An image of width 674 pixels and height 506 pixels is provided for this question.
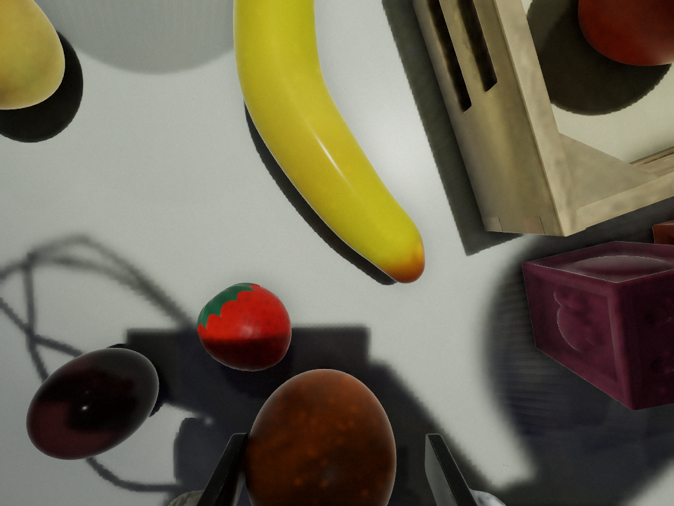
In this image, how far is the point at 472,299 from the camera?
0.154 m

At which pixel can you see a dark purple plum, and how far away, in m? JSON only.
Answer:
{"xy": [61, 421], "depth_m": 0.116}

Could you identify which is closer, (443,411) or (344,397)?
(344,397)

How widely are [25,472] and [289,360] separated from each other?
7.79 inches

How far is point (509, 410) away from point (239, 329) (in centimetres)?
16.8

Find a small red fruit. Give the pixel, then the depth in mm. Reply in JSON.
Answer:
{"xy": [234, 315], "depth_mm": 117}

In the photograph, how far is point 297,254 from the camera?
0.503ft

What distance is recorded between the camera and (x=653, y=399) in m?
0.103

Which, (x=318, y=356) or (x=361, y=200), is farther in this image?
(x=318, y=356)

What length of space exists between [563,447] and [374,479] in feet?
0.475

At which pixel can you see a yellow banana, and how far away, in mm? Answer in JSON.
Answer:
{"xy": [316, 133], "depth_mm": 105}

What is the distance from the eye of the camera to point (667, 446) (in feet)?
0.534

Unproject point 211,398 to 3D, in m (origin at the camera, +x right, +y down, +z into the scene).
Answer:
(-0.079, 0.092, 0.166)

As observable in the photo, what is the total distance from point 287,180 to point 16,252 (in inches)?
6.63

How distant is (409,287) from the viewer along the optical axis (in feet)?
0.506

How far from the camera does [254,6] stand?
0.099 meters

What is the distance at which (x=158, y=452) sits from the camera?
0.172m

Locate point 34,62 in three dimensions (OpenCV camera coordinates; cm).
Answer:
(-13.5, -8.5, 11.7)

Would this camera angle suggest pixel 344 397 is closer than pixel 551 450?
Yes

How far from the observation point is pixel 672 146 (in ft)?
0.446
